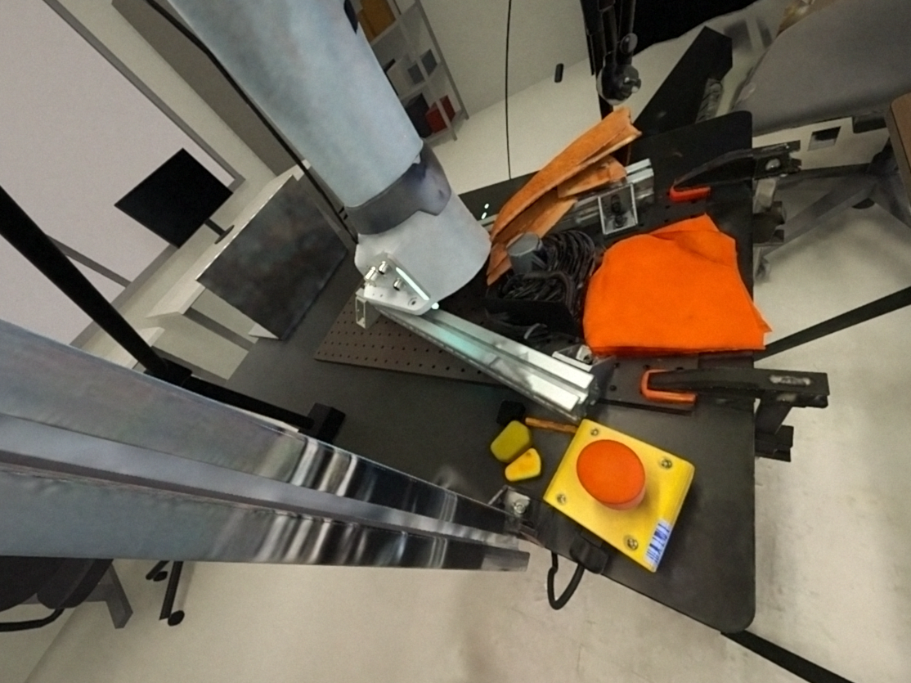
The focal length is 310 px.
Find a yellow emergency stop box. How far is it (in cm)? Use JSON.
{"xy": [626, 490], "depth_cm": 17.1}
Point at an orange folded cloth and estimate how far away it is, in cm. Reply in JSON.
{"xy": [655, 297], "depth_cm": 30.1}
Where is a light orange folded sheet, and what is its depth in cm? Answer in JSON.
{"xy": [573, 172], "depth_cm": 37.9}
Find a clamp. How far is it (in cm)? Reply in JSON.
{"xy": [676, 386], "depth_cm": 24.7}
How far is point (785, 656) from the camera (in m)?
0.542
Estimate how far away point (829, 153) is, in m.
1.121
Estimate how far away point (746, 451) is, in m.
0.232
